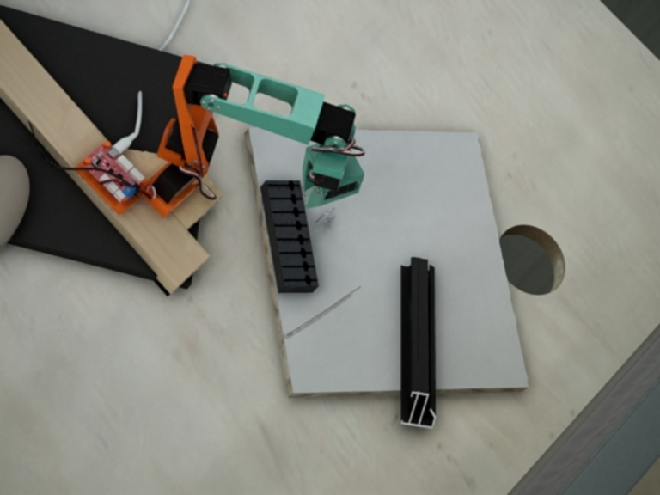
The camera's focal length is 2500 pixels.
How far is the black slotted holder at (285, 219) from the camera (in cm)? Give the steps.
Physical size ≈ 11.9 cm
Opposite edges: (279, 180), (299, 292)
Size in pixels = sqrt((299 - 279)^2 + (292 - 180)^2) = 114 px
Distance from the camera = focal length * physical size / size in pixels = 2500 * 11.9 / 114 = 261.0 cm
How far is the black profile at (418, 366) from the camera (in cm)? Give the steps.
Physical size ≈ 17.4 cm
Opposite edges: (418, 257), (418, 426)
Size in pixels = 426 - 257 = 169 px
Distance from the camera = focal length * physical size / size in pixels = 2500 * 17.4 / 169 = 257.4 cm
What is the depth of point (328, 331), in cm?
248.9
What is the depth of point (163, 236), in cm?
244.7
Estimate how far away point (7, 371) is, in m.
2.354
